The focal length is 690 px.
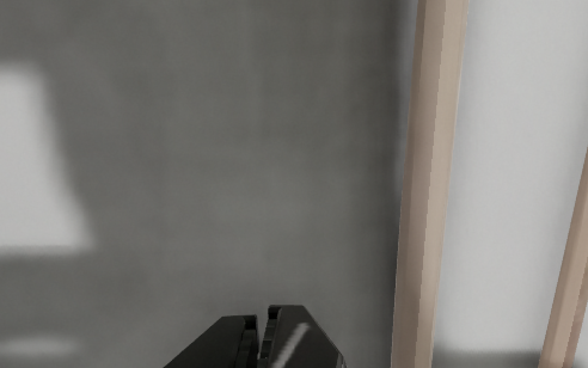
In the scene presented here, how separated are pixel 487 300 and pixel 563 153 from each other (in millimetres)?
29

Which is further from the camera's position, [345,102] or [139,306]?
[139,306]

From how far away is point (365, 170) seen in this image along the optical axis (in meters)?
0.103

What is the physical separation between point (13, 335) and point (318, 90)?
0.071m

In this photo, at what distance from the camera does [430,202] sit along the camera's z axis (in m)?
0.098

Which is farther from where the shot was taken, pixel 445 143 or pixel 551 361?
pixel 551 361

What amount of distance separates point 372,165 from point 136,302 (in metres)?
0.047

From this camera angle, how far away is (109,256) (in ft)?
0.370

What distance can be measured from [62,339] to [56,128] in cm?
4.2

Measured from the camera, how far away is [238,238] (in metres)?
0.110

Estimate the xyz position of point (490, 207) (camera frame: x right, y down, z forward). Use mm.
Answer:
(30, 4, 106)

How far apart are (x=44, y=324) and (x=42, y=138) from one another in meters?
0.037

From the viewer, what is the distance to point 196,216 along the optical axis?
0.108 metres

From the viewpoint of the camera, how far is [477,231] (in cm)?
10.8

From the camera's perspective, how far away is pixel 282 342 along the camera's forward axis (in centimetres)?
7.6

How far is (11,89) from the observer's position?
0.098 m

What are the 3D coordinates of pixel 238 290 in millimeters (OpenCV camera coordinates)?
(-9, 18, 116)

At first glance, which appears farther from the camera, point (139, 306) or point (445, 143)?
point (139, 306)

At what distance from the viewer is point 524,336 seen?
0.119 metres

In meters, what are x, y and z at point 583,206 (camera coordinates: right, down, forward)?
(0.043, 0.003, 0.100)
